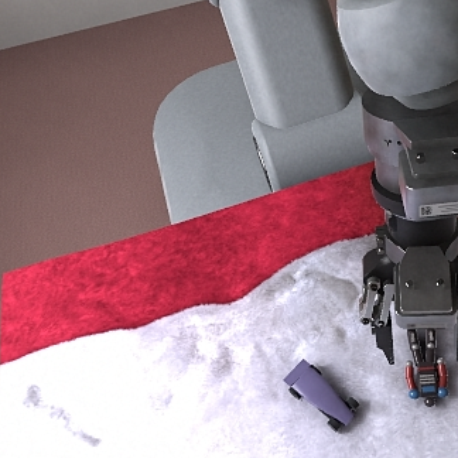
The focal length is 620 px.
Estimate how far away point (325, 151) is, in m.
1.002
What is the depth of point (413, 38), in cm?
33.0
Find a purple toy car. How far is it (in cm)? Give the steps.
Pixel: (334, 409)
Edge pixels: (292, 370), (351, 421)
Size in the image = sqrt((351 - 292)^2 + (421 - 370)^2) = 78 px
True size: about 7.2 cm
Distance from the camera = focal length * true size / size in the image = 620 * 7.2 / 78 = 57.2 cm
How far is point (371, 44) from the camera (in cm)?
34.2
